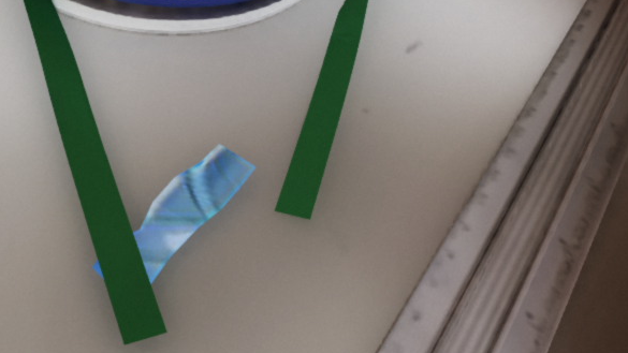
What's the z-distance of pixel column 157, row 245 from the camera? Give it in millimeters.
149 millimeters.

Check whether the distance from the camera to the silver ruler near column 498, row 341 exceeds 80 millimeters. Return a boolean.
True

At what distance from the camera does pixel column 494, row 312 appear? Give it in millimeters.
154 millimeters.

